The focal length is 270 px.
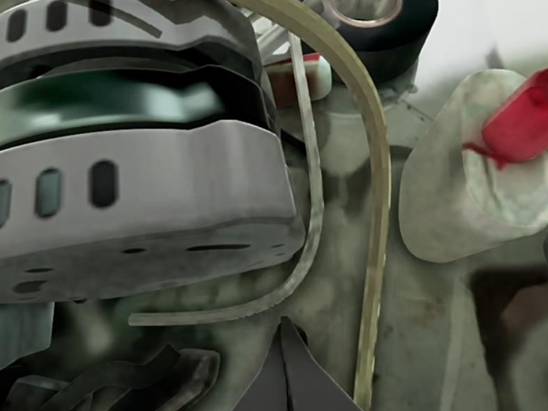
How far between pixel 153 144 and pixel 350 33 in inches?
5.20

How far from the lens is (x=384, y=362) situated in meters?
0.11

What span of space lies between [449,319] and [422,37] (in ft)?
0.44

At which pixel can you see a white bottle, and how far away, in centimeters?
(464, 180), 7.5 centimeters

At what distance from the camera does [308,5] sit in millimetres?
135

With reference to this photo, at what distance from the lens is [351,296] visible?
4.56 inches

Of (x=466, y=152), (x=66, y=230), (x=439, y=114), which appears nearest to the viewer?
(x=66, y=230)

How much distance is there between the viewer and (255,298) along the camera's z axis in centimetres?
11.9

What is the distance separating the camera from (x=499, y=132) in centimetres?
7.1

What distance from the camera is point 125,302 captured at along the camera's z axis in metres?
0.12

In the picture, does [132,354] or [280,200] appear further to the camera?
[132,354]

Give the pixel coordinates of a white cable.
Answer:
[292, 284]

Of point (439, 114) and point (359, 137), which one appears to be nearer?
point (439, 114)

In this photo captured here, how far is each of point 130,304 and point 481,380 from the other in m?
0.15

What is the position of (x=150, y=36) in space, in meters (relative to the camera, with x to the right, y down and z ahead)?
(-0.026, -0.036, 0.060)

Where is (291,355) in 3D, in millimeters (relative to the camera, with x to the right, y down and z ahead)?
(5, 41, 73)

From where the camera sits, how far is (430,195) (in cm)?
9.1

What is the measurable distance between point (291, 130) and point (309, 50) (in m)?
0.04

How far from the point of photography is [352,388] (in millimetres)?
104
